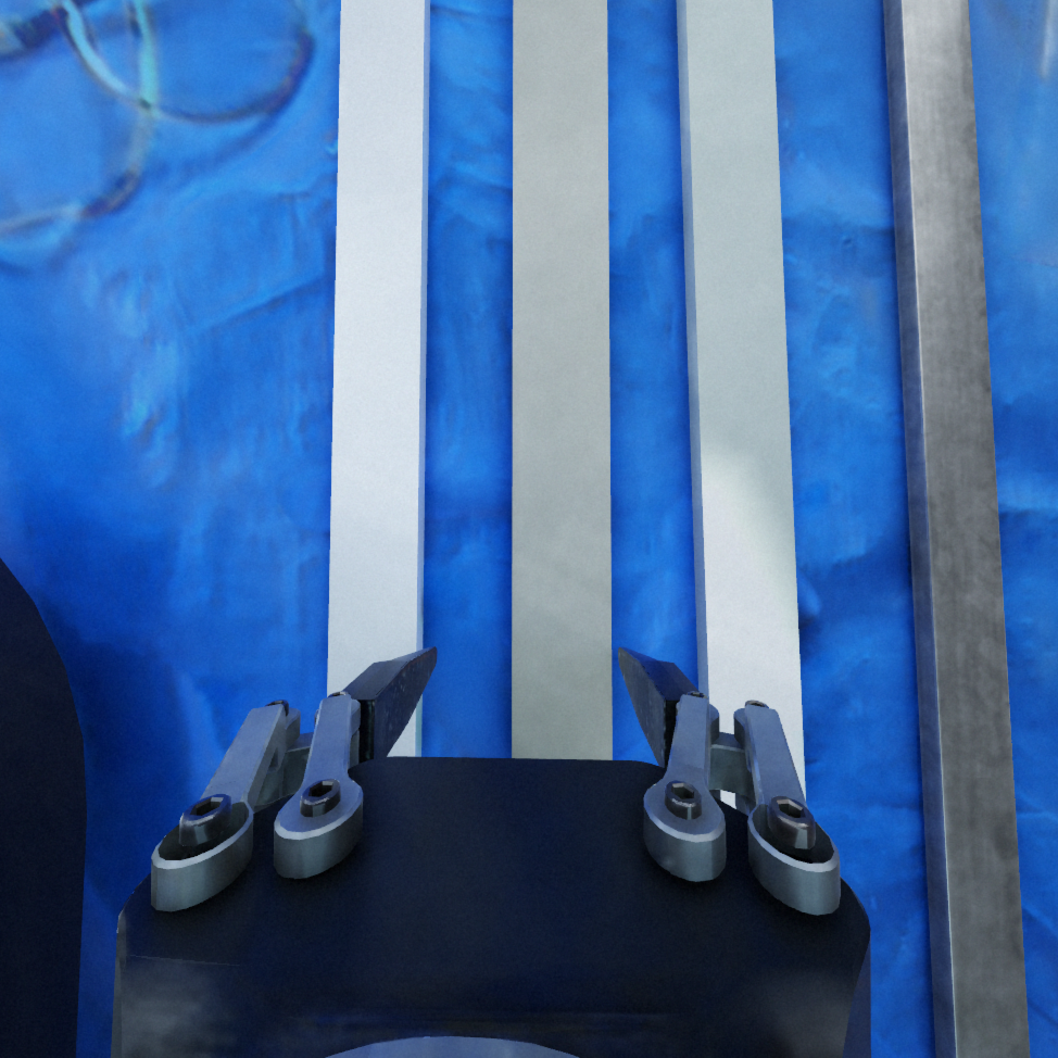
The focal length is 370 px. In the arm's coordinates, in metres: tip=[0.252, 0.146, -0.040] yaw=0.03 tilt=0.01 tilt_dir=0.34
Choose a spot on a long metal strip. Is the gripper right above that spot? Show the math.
Long metal strip: at (570, 470)
Where the gripper would land: (529, 632)
Offset right in the picture ≈ 0.020 m
Offset up in the picture ≈ 0.081 m
Picture right, in the arm's axes = (cos(yaw), sin(yaw)) = (cos(0.03), sin(0.03)) = (1.000, 0.030)
Picture up, in the arm's axes = (-sin(yaw), cos(yaw)) = (-0.030, 1.000)
Move = offset right × picture right + offset up × picture up = 0.020 × (1.000, 0.030) + 0.081 × (-0.030, 1.000) = (0.018, 0.082) m
Target = tip + move = (0.252, 0.146) + (0.018, 0.082) = (0.270, 0.228) m
Distance to move = √(0.018² + 0.082²) = 0.084 m
Lined up (within 0.02 m)? 0.084 ≥ 0.02, so no
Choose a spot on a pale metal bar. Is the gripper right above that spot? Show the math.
Pale metal bar: at (740, 574)
Where the gripper would land: (529, 632)
Offset right in the picture ≈ 0.108 m
Offset up in the picture ≈ 0.029 m
Picture right, in the arm's axes = (cos(yaw), sin(yaw)) = (cos(0.03), sin(0.03)) = (1.000, 0.030)
Picture up, in the arm's axes = (-sin(yaw), cos(yaw)) = (-0.030, 1.000)
Move = offset right × picture right + offset up × picture up = 0.108 × (1.000, 0.030) + 0.029 × (-0.030, 1.000) = (0.107, 0.032) m
Target = tip + move = (0.252, 0.146) + (0.107, 0.032) = (0.359, 0.178) m
Distance to move = √(0.107² + 0.032²) = 0.112 m
Lined up (within 0.02 m)? 0.112 ≥ 0.02, so no
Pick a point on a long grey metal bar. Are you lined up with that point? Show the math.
Long grey metal bar: at (954, 582)
Where the gripper would land: (529, 632)
Offset right in the picture ≈ 0.222 m
Offset up in the picture ≈ 0.024 m
Picture right, in the arm's axes = (cos(yaw), sin(yaw)) = (cos(0.03), sin(0.03)) = (1.000, 0.030)
Picture up, in the arm's axes = (-sin(yaw), cos(yaw)) = (-0.030, 1.000)
Move = offset right × picture right + offset up × picture up = 0.222 × (1.000, 0.030) + 0.024 × (-0.030, 1.000) = (0.221, 0.031) m
Target = tip + move = (0.252, 0.146) + (0.221, 0.031) = (0.473, 0.177) m
Distance to move = √(0.221² + 0.031²) = 0.223 m
Lined up (within 0.02 m)? 0.223 ≥ 0.02, so no
